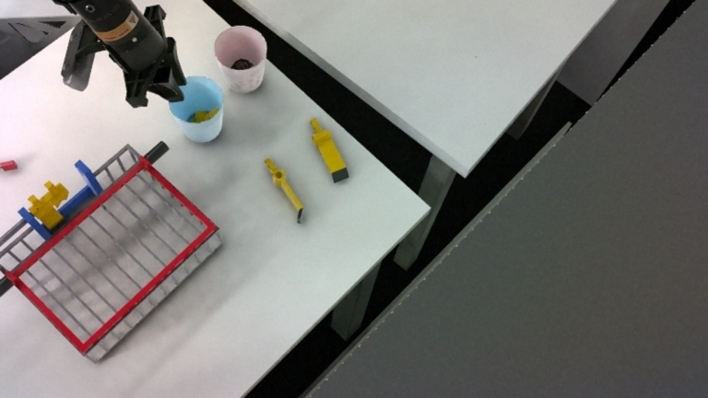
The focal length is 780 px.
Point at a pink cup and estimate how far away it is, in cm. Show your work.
Position in the image: (237, 80)
Edge pixels: (231, 27), (257, 88)
Size in pixels = √((257 − 231)² + (88 − 27)²) = 66 px
Physical size ≈ 9.8 cm
Distance = focal length × physical size / size in pixels = 780 × 9.8 / 66 = 115.8 cm
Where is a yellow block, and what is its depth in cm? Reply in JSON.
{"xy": [54, 193], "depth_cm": 99.9}
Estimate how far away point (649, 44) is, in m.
2.166
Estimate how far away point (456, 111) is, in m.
1.200
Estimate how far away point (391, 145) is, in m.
2.002
